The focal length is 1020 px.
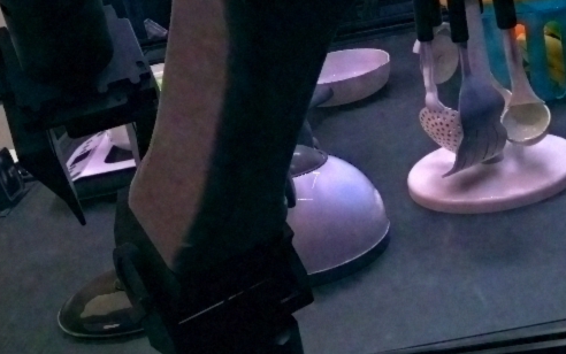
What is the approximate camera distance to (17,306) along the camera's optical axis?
2.642 feet

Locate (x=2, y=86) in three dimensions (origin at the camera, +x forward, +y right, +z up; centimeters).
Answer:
(65.6, -17.5, 5.6)

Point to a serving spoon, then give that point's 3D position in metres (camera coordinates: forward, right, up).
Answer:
(521, 125), at (0.799, 0.188, 0.040)

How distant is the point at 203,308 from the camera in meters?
0.53

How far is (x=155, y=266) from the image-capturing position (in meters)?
0.51

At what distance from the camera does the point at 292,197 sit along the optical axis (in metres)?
0.71

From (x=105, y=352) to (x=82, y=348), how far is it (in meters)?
0.02

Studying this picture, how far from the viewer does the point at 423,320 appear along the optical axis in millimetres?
640

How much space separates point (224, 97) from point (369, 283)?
1.099 feet

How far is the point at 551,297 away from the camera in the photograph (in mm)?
629

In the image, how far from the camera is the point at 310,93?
42.1cm

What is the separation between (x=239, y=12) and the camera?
347 mm

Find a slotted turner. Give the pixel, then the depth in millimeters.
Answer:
[482, 140], 765 millimeters

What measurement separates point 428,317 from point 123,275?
206 millimetres

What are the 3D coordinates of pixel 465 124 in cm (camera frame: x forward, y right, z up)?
(74.9, 13.4, 3.9)

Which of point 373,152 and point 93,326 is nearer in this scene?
point 93,326

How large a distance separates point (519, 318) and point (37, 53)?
32.6cm

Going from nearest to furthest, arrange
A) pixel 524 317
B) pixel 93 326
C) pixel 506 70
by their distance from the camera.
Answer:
1. pixel 524 317
2. pixel 93 326
3. pixel 506 70
